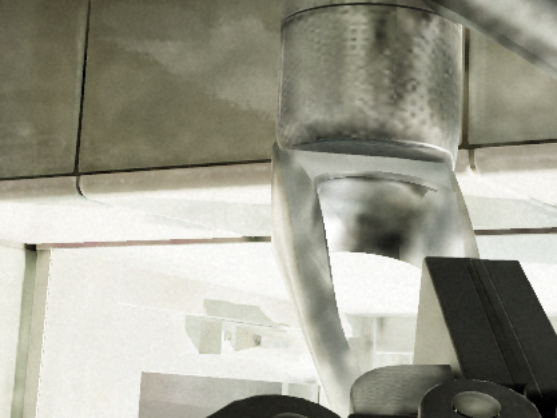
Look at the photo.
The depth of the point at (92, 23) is 47.9 cm.
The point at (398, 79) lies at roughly 31.1 cm from the camera.
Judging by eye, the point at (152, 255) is 63.6 cm from the camera.
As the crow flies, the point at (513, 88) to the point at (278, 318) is 43.3 cm.
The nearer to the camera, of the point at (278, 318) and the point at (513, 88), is the point at (513, 88).
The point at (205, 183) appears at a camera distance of 44.1 cm.
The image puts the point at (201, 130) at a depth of 44.4 cm.
